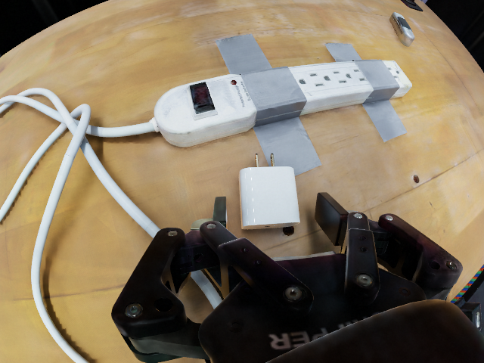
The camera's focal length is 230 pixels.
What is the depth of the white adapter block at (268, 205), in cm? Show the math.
True span ≈ 4.5 cm
Edges: (267, 167), (270, 228)
Span in the image = √((270 − 267)² + (228 − 167)²) = 61 px
Depth = focal length × true span ÷ span in the image = 230 × 4.5 ÷ 61 = 17.0 cm
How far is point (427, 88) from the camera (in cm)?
25.8
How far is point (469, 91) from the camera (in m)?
0.28
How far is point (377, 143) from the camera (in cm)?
21.5
